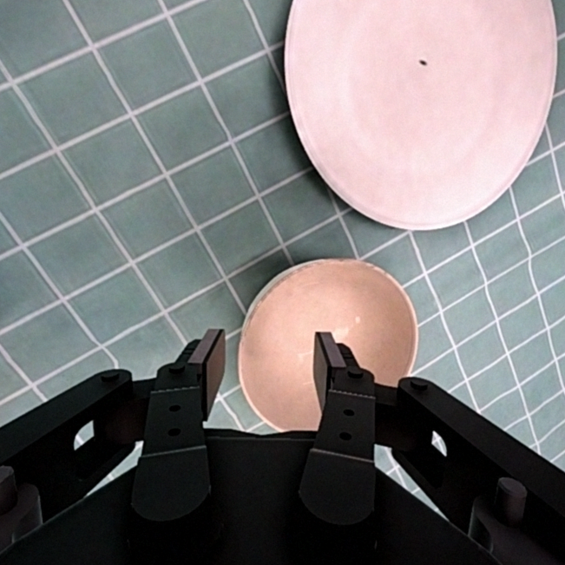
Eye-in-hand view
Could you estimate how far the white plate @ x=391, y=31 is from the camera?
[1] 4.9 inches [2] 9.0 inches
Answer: 2
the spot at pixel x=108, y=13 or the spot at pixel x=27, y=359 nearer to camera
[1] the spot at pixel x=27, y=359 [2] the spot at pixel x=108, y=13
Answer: 2
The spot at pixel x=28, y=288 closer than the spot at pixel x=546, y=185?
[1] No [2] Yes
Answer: 2
